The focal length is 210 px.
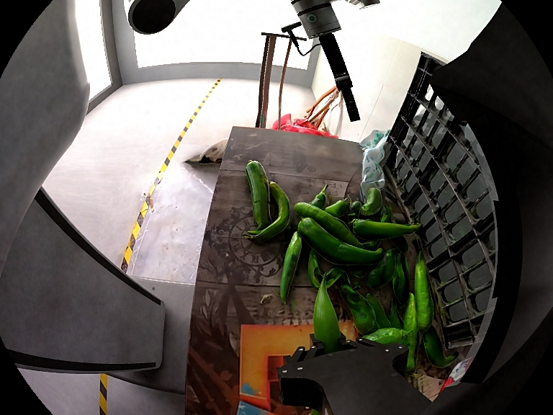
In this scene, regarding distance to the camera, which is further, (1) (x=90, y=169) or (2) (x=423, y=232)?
(1) (x=90, y=169)

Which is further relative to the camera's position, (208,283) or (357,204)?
(357,204)

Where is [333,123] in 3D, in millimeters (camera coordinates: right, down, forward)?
(513, -752, 1735)

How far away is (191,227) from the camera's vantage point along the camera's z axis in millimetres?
1088

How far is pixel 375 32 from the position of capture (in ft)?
2.98

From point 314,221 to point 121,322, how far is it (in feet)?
1.42

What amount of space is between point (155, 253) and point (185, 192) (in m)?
0.44

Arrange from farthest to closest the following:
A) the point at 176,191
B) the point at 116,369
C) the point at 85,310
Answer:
the point at 176,191
the point at 116,369
the point at 85,310

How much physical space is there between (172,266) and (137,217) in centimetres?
41.2

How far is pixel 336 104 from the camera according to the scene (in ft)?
5.46

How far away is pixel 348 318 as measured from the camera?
22.3 centimetres

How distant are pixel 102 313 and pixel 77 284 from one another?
0.291ft

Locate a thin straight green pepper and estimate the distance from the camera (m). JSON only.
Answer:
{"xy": [293, 251], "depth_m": 0.256}

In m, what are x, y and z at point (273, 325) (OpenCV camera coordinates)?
(-0.004, 0.133, 0.211)

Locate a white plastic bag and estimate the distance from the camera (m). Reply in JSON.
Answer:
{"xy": [376, 154], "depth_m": 0.408}

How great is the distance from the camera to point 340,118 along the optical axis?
5.181 feet

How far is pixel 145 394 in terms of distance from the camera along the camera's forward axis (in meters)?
0.52

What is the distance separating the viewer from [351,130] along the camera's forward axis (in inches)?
53.45

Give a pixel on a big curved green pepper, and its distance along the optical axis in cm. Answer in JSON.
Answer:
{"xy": [326, 247], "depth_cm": 25.3}

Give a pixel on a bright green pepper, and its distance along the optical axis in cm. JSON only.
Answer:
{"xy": [422, 287], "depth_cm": 23.2}

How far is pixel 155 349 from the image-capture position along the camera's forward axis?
431mm

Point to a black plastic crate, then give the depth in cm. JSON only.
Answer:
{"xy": [421, 77], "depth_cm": 25.6}
